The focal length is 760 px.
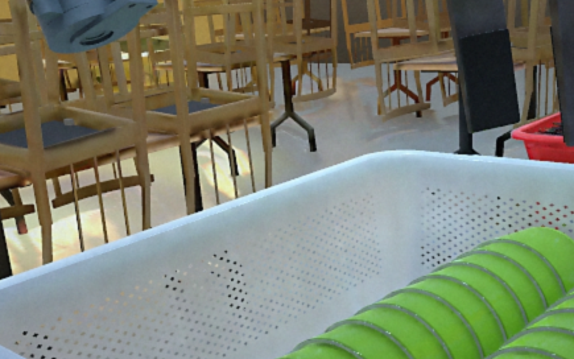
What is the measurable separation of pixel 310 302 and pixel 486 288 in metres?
0.213

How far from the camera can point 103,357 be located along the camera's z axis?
581 mm

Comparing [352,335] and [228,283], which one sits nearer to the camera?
[352,335]

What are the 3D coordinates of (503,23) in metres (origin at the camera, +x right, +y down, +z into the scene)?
(0.119, -0.086, 0.415)

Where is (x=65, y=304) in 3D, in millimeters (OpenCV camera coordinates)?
(-164, 92, 560)

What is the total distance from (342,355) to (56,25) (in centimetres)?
28.7

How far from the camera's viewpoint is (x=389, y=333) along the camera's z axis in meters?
0.512

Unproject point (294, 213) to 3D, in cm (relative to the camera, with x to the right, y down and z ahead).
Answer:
(0.8, 3.3, 73.7)

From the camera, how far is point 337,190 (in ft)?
2.569

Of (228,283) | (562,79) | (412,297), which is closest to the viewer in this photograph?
(562,79)

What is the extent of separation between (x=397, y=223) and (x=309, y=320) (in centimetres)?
16.5

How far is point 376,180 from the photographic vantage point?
2.724 ft

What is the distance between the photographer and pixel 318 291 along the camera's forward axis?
75.8cm

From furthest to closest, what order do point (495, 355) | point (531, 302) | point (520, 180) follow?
point (520, 180) → point (531, 302) → point (495, 355)

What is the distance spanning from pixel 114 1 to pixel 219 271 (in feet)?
0.862

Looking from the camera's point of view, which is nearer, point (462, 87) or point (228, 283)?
point (462, 87)

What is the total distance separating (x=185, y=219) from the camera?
0.653 m

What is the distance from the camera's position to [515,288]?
600 millimetres

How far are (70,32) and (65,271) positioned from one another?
0.174m

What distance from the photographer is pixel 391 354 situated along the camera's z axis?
0.499 meters

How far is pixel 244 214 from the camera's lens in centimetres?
69.0

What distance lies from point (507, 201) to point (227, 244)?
0.289 metres
